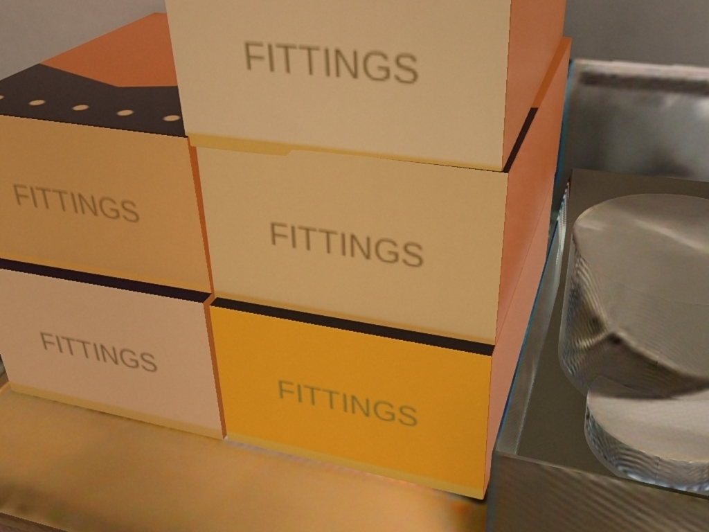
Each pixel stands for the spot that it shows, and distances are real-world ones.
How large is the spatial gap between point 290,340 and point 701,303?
208mm

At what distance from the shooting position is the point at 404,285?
37.5 cm

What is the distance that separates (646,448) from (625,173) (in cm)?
19.9

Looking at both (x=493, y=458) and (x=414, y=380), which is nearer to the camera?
(x=493, y=458)

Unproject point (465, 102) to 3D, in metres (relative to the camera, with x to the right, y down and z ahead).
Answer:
(0.044, -0.065, 0.321)

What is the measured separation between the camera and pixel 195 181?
1.267 ft

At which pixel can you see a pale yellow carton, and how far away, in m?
[345,267], 0.381 m

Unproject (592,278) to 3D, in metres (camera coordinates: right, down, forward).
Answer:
(0.130, 0.007, 0.443)

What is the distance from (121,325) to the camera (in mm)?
439

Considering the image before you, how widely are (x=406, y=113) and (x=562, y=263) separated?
0.925 feet

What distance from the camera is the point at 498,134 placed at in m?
0.323

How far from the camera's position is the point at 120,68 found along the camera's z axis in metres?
0.469

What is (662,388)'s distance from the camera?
438 mm

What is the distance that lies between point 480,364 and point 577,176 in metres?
0.219

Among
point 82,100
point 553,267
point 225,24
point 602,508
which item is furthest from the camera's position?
point 553,267

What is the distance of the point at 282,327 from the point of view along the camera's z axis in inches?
15.81

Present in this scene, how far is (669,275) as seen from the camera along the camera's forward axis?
43.0 centimetres

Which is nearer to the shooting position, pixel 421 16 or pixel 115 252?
pixel 421 16
